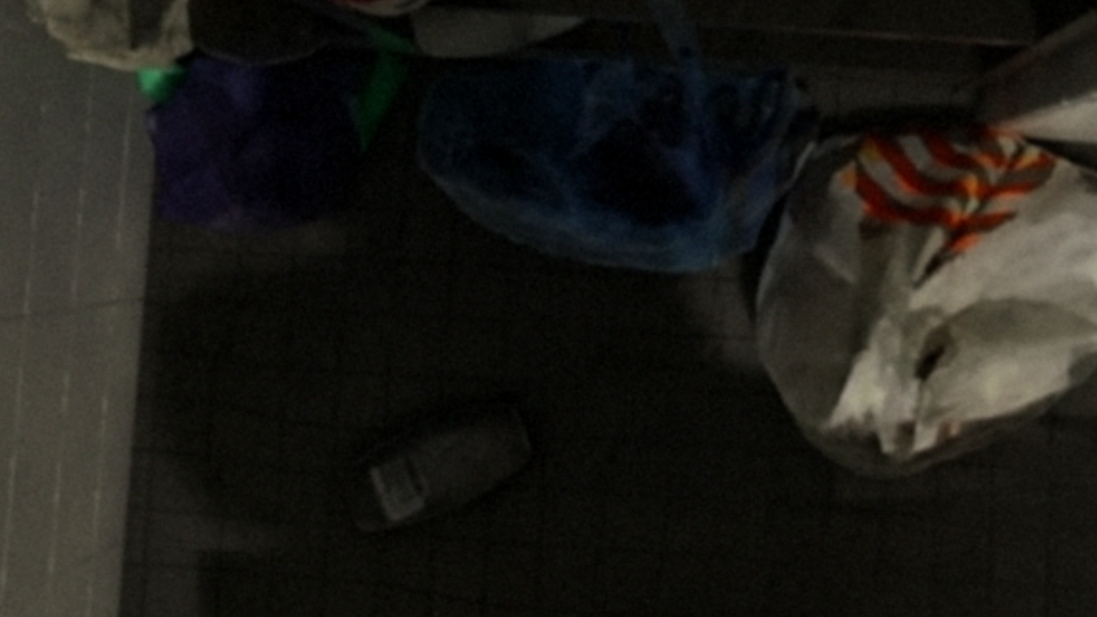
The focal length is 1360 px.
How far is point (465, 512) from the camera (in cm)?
127.1
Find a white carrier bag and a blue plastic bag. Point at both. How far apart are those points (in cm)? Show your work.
White carrier bag: at (928, 318), depth: about 108.9 cm
Blue plastic bag: at (483, 141), depth: about 108.3 cm
Gap across the image: about 38.4 cm
Depth gap = 108.9 - 108.3 = 0.6 cm
Straight-line distance = sqrt(gap across the image^2 + depth gap^2) = sqrt(38.4^2 + 0.6^2) = 38.4 cm
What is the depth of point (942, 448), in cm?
109.3
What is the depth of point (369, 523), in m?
1.24
